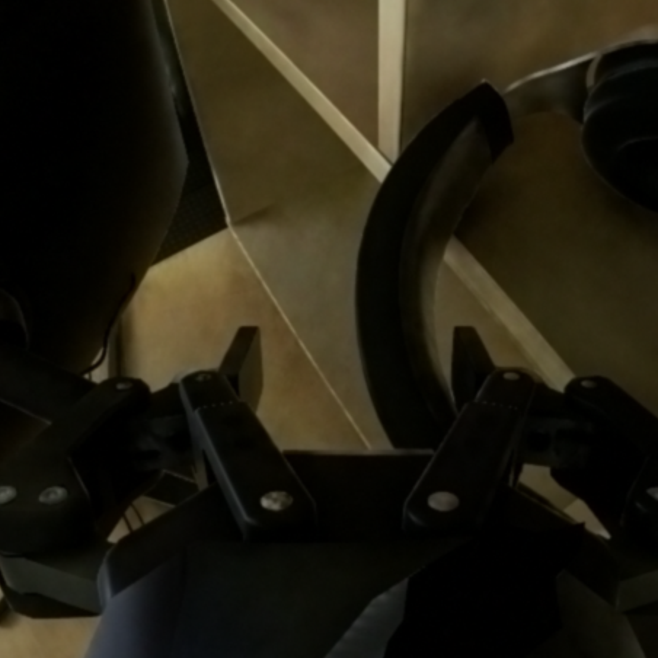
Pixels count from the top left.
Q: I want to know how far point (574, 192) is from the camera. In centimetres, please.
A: Roughly 23.6 centimetres.
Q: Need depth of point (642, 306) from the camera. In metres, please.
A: Roughly 0.207 metres.
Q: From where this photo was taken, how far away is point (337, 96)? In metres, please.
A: Roughly 0.274 metres.
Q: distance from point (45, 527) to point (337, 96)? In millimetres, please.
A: Roughly 247 millimetres.
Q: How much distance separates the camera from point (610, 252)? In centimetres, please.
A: Roughly 22.0 centimetres.
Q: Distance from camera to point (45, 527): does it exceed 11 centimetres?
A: No.
